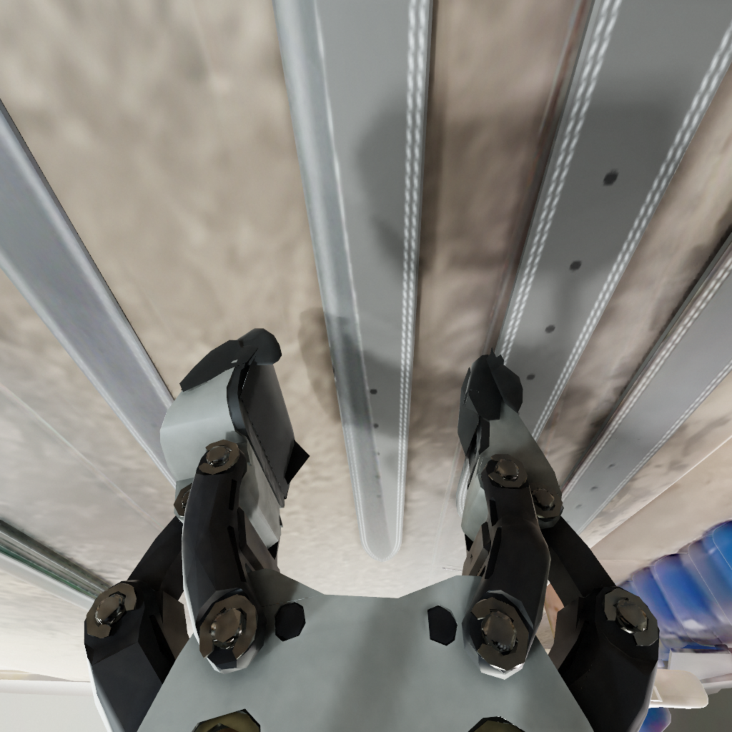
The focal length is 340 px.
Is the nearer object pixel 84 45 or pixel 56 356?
pixel 84 45

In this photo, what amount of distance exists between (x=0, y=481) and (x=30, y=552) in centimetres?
12.2

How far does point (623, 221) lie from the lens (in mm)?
102

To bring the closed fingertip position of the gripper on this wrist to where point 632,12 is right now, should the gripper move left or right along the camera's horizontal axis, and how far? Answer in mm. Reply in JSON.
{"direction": "right", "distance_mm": 53}

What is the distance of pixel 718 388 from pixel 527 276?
0.12m

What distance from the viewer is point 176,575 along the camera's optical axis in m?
0.08

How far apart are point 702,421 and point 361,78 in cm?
21.8

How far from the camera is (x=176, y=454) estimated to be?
8.3cm

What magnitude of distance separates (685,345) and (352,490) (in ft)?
0.62

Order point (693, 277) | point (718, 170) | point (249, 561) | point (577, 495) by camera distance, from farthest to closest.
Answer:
point (577, 495), point (693, 277), point (718, 170), point (249, 561)

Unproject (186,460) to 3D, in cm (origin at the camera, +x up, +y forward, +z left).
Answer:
(-2.3, 8.5, 4.4)

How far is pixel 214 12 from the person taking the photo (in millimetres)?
76

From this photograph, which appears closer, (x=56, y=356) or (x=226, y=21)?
(x=226, y=21)

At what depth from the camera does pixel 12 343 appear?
0.481 feet

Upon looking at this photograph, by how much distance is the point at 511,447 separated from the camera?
0.09 metres

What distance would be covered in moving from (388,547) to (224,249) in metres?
0.27

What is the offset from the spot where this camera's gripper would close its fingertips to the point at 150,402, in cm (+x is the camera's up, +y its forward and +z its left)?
(-1.7, 3.6, 10.8)

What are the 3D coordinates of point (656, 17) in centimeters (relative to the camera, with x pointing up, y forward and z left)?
(7.4, 7.3, -6.2)

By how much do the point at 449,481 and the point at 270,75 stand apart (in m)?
0.22

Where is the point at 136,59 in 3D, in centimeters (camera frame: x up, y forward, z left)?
(7.3, 8.1, 5.4)

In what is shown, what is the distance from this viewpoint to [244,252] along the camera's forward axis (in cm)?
11.4

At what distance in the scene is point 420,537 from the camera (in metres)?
0.29

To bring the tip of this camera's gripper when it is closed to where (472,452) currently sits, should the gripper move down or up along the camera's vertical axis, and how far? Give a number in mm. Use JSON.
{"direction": "down", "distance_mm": 27}

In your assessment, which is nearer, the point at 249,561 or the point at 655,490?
the point at 249,561

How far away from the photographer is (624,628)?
6.3 centimetres

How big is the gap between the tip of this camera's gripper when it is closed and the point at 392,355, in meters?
0.01

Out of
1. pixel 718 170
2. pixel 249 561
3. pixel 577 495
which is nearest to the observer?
pixel 249 561
